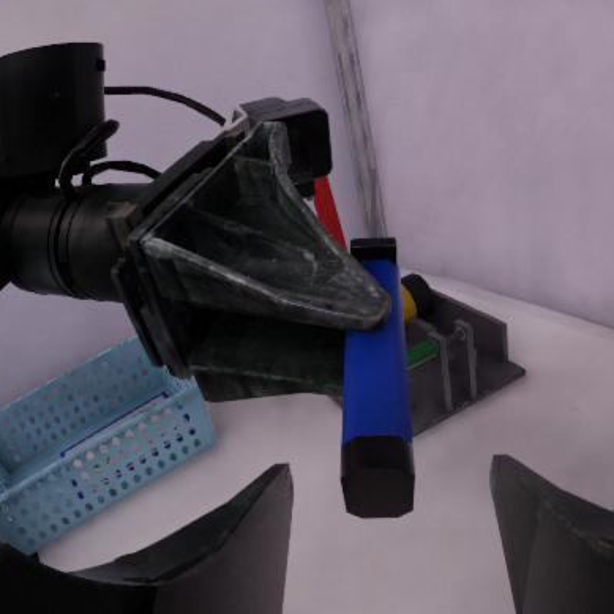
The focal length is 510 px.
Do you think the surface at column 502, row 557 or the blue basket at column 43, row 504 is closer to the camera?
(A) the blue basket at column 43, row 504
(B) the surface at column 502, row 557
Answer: B
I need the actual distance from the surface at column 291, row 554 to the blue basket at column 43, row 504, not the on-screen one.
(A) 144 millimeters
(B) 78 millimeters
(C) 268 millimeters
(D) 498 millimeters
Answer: C
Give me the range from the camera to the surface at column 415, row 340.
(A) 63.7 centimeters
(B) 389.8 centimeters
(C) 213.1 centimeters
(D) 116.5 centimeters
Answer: A
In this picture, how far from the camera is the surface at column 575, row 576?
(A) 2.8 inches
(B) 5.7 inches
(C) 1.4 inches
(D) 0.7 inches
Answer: A
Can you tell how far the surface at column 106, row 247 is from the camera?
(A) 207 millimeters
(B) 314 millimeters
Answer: A
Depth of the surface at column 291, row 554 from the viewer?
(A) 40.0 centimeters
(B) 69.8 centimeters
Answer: A
